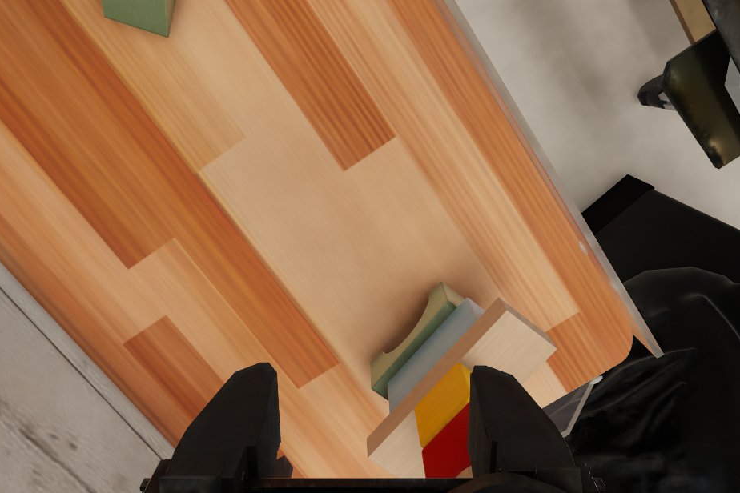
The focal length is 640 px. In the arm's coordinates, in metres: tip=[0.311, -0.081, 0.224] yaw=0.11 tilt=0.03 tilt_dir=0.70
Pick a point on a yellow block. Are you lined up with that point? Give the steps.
Yellow block: pixel (453, 395)
Spot straight below the gripper: (366, 241)
Error right in the image: about 0.033 m
Error up in the image: about -0.036 m
Image right, in the arm's axes = (cos(yaw), sin(yaw)) = (cos(0.11), sin(0.11)) = (0.994, 0.110)
Image up, in the arm's axes = (-sin(yaw), cos(yaw)) = (-0.110, 0.994)
Move = error right * image right + error up * image up = 0.033 * (0.994, 0.110) + (-0.036) * (-0.110, 0.994) = (0.037, -0.032) m
New position = tip + move = (0.311, -0.081) + (0.037, -0.032) = (0.348, -0.113) m
Distance to move = sqrt(0.037^2 + (-0.032)^2) = 0.049 m
Lined up (within 0.02 m)? 0.049 >= 0.02, so no
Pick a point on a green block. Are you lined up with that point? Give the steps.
Green block: pixel (444, 295)
Spot straight below the gripper: (366, 241)
Error right in the image: about 0.038 m
Error up in the image: about -0.022 m
Image right, in the arm's axes = (cos(yaw), sin(yaw)) = (cos(0.11), sin(0.11)) = (0.994, 0.110)
Image up, in the arm's axes = (-sin(yaw), cos(yaw)) = (-0.110, 0.994)
Move = error right * image right + error up * image up = 0.038 * (0.994, 0.110) + (-0.022) * (-0.110, 0.994) = (0.040, -0.018) m
New position = tip + move = (0.311, -0.081) + (0.040, -0.018) = (0.351, -0.099) m
Distance to move = sqrt(0.040^2 + (-0.018)^2) = 0.044 m
Lined up (within 0.02 m)? 0.044 >= 0.02, so no
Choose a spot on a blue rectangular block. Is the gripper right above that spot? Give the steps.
Blue rectangular block: pixel (456, 330)
Spot straight below the gripper: (366, 241)
Error right in the image: about 0.040 m
Error up in the image: about -0.028 m
Image right, in the arm's axes = (cos(yaw), sin(yaw)) = (cos(0.11), sin(0.11)) = (0.994, 0.110)
Image up, in the arm's axes = (-sin(yaw), cos(yaw)) = (-0.110, 0.994)
Move = error right * image right + error up * image up = 0.040 * (0.994, 0.110) + (-0.028) * (-0.110, 0.994) = (0.043, -0.023) m
New position = tip + move = (0.311, -0.081) + (0.043, -0.023) = (0.354, -0.104) m
Distance to move = sqrt(0.043^2 + (-0.023)^2) = 0.049 m
Lined up (within 0.02 m)? 0.049 >= 0.02, so no
